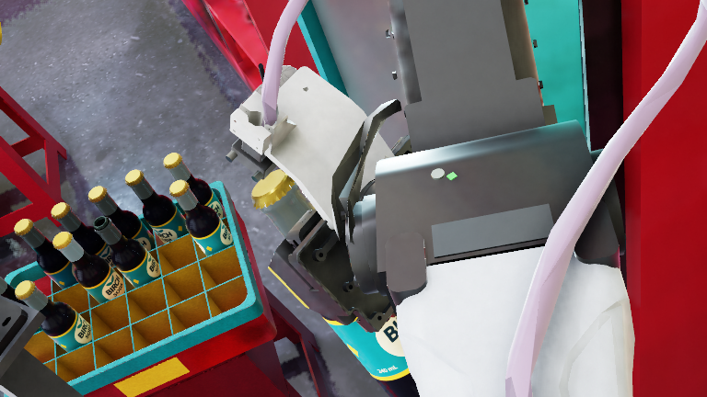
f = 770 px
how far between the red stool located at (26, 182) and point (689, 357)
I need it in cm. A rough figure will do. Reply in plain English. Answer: A straight line from the red stool located at (26, 182) to point (689, 357) would be 178 cm long.
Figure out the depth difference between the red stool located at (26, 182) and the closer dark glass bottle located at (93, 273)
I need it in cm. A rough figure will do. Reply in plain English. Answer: The camera's distance to the red stool located at (26, 182) is greater than its distance to the dark glass bottle located at (93, 273) by 91 cm.
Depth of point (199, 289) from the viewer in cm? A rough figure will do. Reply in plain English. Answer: The distance between the camera and point (199, 289) comes out to 125 cm.
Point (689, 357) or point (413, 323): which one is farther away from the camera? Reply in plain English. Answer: Between point (689, 357) and point (413, 323), the object deeper in the scene is point (689, 357).
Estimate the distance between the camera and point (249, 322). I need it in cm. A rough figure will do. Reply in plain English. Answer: Looking through the camera, point (249, 322) is about 114 cm away.
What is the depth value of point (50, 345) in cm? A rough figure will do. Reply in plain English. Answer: The photo places point (50, 345) at a depth of 123 cm.
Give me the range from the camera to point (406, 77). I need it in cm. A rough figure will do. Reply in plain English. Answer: The camera is separated from point (406, 77) by 32 cm.
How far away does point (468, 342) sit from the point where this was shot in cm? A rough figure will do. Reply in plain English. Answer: Relative to the camera, point (468, 342) sits at a depth of 20 cm.
